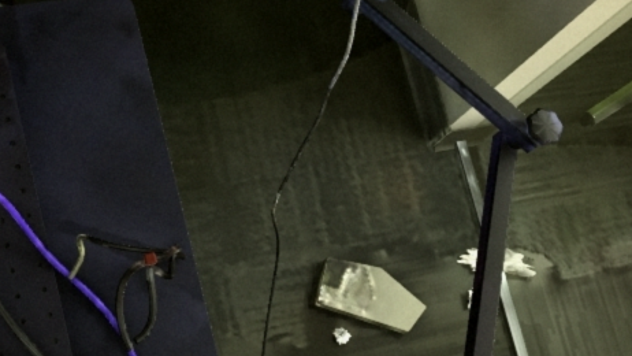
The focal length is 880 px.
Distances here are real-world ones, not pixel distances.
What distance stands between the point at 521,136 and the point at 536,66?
720 mm

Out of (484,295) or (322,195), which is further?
(322,195)

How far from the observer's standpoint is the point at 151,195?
0.916 meters

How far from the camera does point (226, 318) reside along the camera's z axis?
1660 mm

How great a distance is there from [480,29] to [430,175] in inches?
14.32

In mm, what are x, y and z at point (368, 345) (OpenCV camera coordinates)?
(102, 326, 1717)

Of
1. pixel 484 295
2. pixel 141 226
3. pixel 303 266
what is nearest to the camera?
pixel 484 295

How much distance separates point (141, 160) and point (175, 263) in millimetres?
115

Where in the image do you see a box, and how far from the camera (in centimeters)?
[354, 286], 171.2 centimeters

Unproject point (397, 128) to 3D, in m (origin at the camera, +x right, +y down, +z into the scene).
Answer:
(0.172, -0.105, 1.871)

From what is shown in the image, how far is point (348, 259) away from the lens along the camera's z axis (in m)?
1.757

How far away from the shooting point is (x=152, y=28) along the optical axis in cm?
179.3

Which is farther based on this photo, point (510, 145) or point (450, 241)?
point (450, 241)

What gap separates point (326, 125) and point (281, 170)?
0.465 feet

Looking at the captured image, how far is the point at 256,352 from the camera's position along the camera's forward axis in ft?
5.434

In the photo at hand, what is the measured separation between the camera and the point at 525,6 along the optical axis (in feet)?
4.820

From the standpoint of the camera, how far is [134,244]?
89.7 centimetres

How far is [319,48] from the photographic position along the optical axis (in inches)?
73.93
